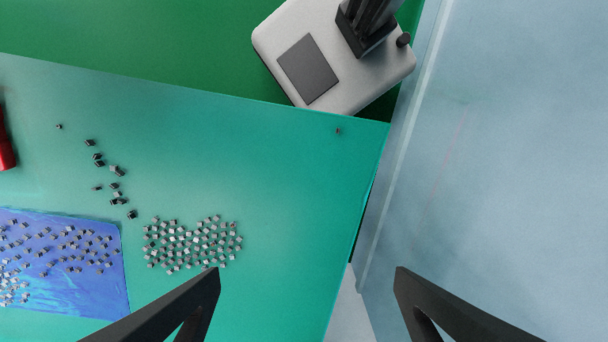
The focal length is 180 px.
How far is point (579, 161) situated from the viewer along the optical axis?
0.268 metres

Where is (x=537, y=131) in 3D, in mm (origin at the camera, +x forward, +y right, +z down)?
(322, 428, -73)

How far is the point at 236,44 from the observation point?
0.814m

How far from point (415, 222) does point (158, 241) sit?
26.67 inches

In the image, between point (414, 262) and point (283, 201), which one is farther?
point (414, 262)

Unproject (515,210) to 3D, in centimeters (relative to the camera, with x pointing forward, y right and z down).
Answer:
(33.4, 40.2, 7.4)

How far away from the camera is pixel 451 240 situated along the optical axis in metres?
0.453

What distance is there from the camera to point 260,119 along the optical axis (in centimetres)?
17.2

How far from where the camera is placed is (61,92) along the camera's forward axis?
0.168m

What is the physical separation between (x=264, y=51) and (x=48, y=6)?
1.046m

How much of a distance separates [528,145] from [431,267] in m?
0.370

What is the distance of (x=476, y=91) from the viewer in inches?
17.87

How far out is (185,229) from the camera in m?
0.202

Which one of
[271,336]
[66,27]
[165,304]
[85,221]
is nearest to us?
[165,304]

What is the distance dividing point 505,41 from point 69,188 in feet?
2.673

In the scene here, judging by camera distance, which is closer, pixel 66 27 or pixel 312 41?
pixel 312 41

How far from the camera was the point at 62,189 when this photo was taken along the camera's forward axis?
0.629 ft
